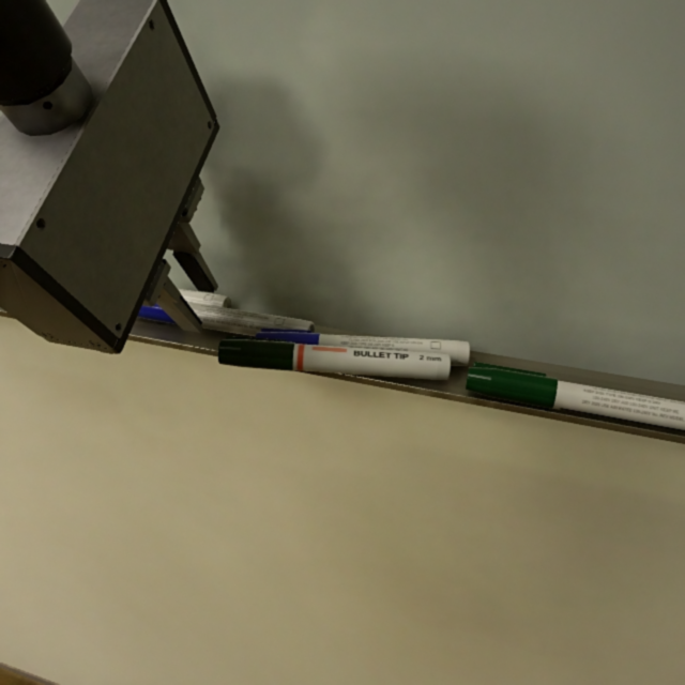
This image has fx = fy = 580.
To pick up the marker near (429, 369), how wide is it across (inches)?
Approximately 0.6 inches.
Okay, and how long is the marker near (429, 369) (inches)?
Approximately 3.7 inches.
